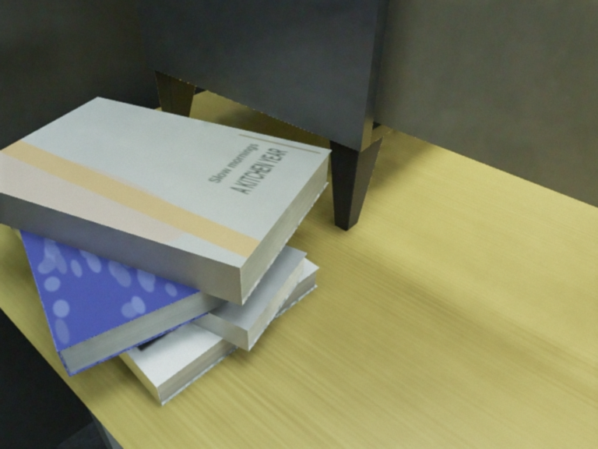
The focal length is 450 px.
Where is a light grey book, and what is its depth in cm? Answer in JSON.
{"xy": [136, 172], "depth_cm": 32.4}
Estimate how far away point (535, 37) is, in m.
0.262
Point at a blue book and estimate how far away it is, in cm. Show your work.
Pixel: (110, 303)
Edge pixels: (89, 367), (124, 264)
Size in the image = sqrt((124 - 89)**2 + (367 - 264)**2) = 109 px
True size ~ 6.6 cm
Distance = focal length * true size / size in the image = 450 * 6.6 / 109 = 27.2 cm
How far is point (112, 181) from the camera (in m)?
0.314
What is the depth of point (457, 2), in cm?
28.2
